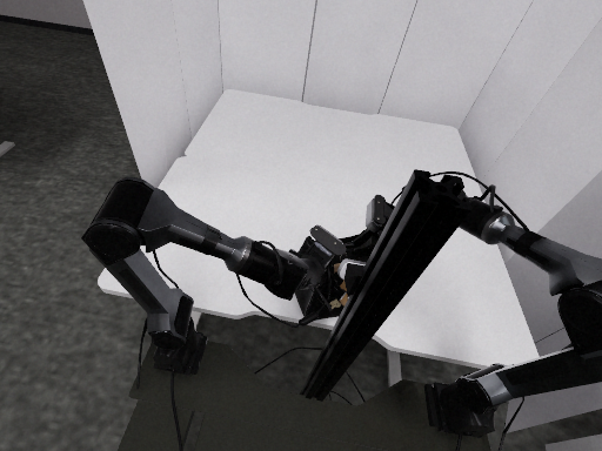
[request] Find the distance between the spot at <280, 67> and the camera.
[reply] 152.7 cm
[request] is the camera less than 100 cm away from the spot at <228, 324>
[reply] no
[request] distance camera the spot at <481, 404>
[reply] 57.0 cm
[request] Compared with the spot at <138, 180>, is the spot at <381, 1> farther from the camera?
[reply] yes
[request] Work out how far the spot at <547, 152> is from the camera's viewpoint.
[reply] 102.6 cm
[request] How far does the camera sit from the spot at <488, 270>?
[reply] 102.8 cm
[request] what's the real distance the spot at <280, 67> to the spot at <381, 1>
[reply] 50.5 cm
